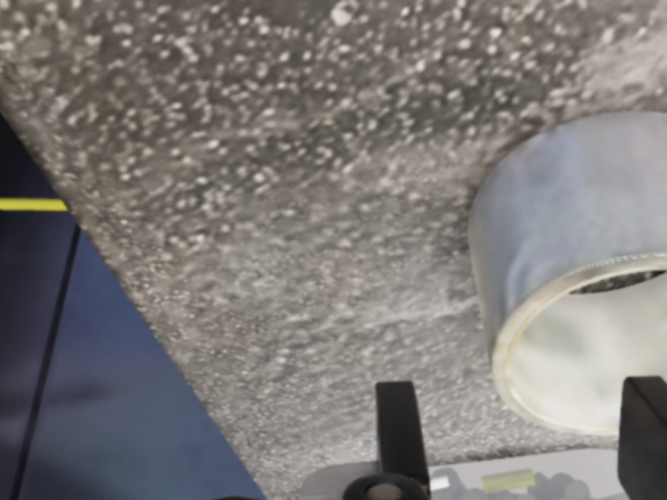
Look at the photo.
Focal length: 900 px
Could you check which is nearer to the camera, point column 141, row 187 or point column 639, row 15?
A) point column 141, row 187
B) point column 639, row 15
B
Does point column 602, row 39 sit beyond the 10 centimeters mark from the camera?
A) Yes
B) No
A
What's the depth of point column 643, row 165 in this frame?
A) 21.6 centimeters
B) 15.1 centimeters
A
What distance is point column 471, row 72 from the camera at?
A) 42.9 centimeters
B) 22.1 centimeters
B
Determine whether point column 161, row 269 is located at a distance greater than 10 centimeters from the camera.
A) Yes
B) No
A
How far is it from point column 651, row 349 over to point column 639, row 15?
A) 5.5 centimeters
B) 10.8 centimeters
B
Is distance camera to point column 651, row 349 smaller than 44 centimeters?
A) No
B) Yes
B
